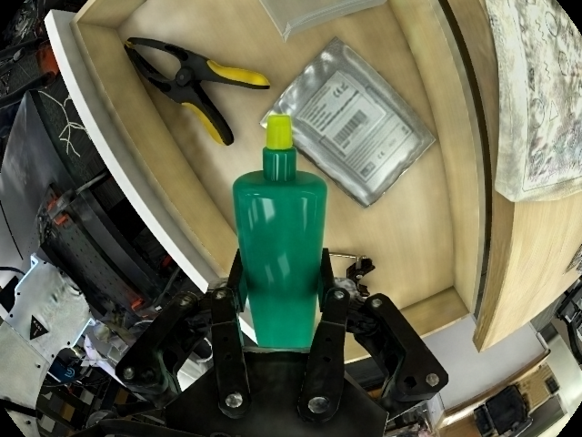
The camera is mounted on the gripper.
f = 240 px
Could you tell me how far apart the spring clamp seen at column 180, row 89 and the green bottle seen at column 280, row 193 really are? 21.9 cm.
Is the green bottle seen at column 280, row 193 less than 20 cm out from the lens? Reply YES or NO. YES.
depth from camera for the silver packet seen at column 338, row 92 24.0 cm.
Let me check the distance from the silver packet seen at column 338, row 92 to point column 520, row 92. 19.1 cm.
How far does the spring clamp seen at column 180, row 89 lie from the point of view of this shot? 22.2 cm.
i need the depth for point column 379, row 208 32.7 cm.
